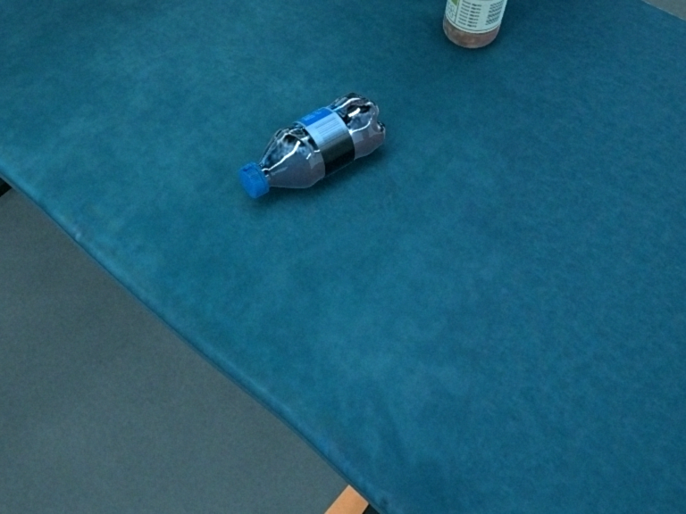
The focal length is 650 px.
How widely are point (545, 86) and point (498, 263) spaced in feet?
0.81

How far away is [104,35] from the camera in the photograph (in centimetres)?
73.2

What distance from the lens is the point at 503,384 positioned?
21.39 inches

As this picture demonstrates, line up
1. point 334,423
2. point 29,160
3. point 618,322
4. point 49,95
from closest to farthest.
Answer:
point 334,423, point 618,322, point 29,160, point 49,95

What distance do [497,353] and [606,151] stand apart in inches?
10.76

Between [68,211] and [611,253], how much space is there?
20.25 inches

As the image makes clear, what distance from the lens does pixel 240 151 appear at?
657 millimetres

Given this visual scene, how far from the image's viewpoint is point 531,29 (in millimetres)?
777

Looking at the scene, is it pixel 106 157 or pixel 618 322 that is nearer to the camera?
pixel 618 322

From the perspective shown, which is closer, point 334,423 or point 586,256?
point 334,423

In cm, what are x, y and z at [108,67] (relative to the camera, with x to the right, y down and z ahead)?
(-25.5, -20.7, 70.7)

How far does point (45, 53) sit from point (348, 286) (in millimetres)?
435

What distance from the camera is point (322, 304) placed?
0.57 metres

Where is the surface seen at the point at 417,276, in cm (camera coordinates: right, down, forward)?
(6.8, 1.8, 59.3)

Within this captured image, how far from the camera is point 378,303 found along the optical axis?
576 millimetres

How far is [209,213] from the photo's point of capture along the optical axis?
61.5 centimetres

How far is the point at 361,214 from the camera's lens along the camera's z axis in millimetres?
624
